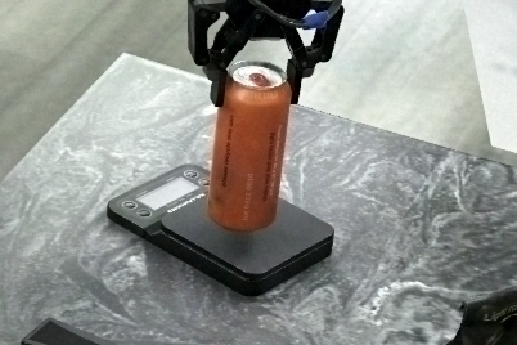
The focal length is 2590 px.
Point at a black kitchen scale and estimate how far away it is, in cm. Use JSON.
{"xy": [162, 214], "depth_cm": 250.6}
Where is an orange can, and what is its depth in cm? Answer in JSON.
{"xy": [247, 121], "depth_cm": 237.0}
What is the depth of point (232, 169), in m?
2.395
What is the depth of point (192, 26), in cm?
233.4
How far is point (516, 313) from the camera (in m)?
2.293
